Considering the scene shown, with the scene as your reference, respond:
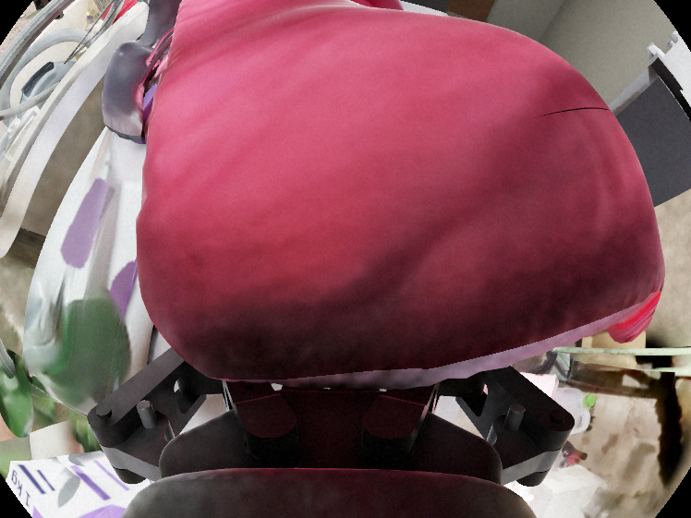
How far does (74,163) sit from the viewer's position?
0.257 metres

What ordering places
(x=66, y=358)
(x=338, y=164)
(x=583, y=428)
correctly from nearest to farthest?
(x=338, y=164) → (x=66, y=358) → (x=583, y=428)

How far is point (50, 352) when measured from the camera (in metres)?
0.118

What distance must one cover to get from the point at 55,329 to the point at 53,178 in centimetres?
27.3

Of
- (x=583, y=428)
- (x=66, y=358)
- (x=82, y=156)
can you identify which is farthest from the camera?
(x=583, y=428)

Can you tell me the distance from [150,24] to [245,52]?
0.715 feet

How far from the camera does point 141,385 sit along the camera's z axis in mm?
65

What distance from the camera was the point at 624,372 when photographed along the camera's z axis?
1.843ft

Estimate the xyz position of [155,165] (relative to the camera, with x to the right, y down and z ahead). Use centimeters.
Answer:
(-5.1, -2.5, 6.0)

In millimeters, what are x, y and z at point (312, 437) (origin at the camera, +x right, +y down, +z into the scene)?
(-8, 43, 58)

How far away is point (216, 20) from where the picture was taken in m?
0.093

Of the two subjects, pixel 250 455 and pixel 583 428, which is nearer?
pixel 250 455

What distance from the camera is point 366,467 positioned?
0.048 metres

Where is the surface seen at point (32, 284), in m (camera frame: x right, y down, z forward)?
(-0.240, 0.020, 0.115)

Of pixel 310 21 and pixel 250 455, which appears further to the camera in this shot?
pixel 310 21

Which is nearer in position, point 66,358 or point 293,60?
point 293,60

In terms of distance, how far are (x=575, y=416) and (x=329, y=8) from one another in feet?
3.821

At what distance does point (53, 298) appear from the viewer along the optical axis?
0.125 m

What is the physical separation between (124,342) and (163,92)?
0.605 ft

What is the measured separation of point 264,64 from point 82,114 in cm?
42.8

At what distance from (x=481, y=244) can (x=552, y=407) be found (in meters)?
0.065

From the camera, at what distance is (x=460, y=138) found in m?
0.039

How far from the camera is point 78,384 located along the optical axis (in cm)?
12.8
